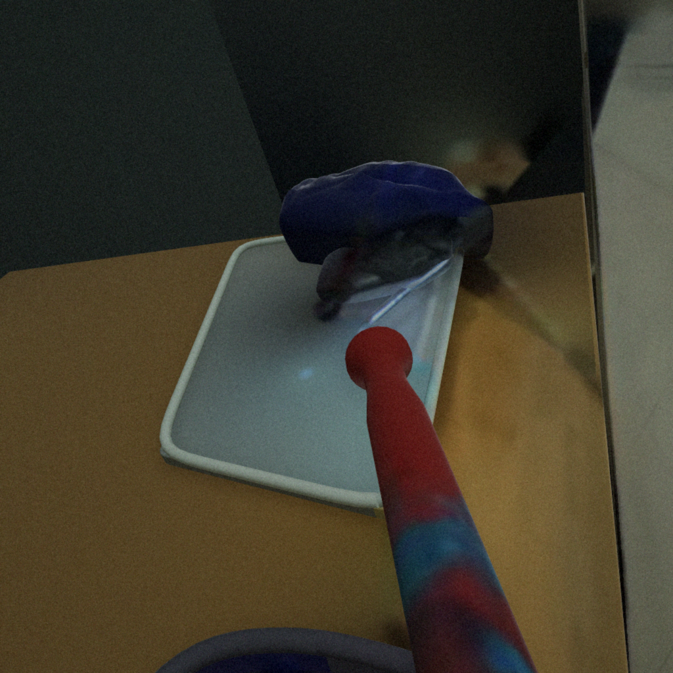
<question>The red rod seen at (474, 627) and the blue cloth seen at (390, 204): which one is nearer to the camera?</question>
<answer>The red rod.</answer>
<question>The spot at pixel (213, 649) and the spot at pixel (81, 558): which one is nearer to the camera?</question>
<answer>The spot at pixel (213, 649).</answer>
<question>The spot at pixel (560, 576) and the spot at pixel (336, 274): which one is nearer to the camera?</question>
<answer>The spot at pixel (560, 576).</answer>
<question>The spot at pixel (599, 439) and the spot at pixel (443, 217): which one is nearer to the camera?</question>
<answer>The spot at pixel (599, 439).</answer>
<question>From where this photo was taken, how far away is the spot at pixel (475, 438) in cm?</question>
<answer>26.3 cm.</answer>
